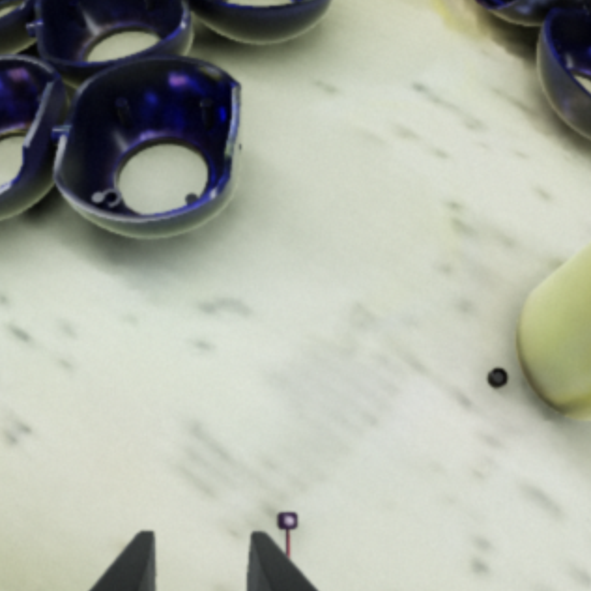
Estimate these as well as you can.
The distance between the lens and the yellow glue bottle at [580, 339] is 15.3 cm.
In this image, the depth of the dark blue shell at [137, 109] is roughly 20.8 cm.
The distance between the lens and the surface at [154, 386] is 18.4 cm.
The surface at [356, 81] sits 23.3 cm from the camera.
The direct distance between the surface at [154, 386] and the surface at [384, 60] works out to 16.2 cm.
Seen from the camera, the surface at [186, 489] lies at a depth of 17.4 cm.
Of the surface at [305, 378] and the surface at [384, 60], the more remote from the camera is the surface at [384, 60].
